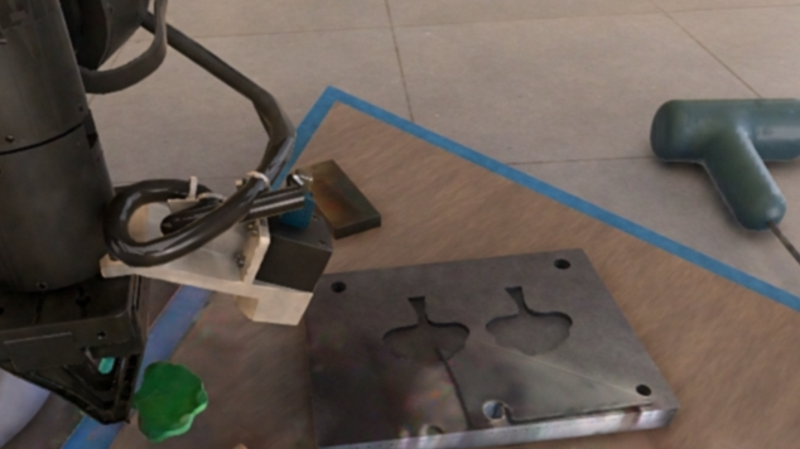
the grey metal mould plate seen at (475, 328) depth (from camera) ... 38.9 cm
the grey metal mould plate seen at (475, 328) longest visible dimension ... 20.0 cm
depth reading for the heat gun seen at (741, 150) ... 55.7 cm
